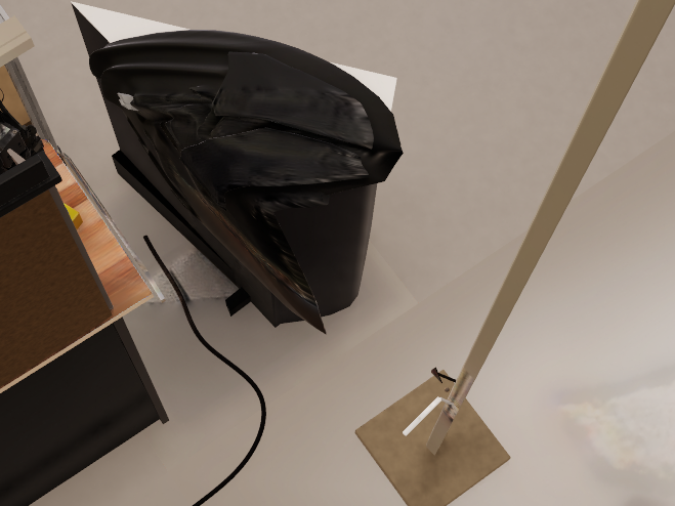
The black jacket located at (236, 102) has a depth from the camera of 1.41 meters.
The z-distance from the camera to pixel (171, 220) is 1.92 meters.
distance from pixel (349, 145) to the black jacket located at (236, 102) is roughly 0.15 meters
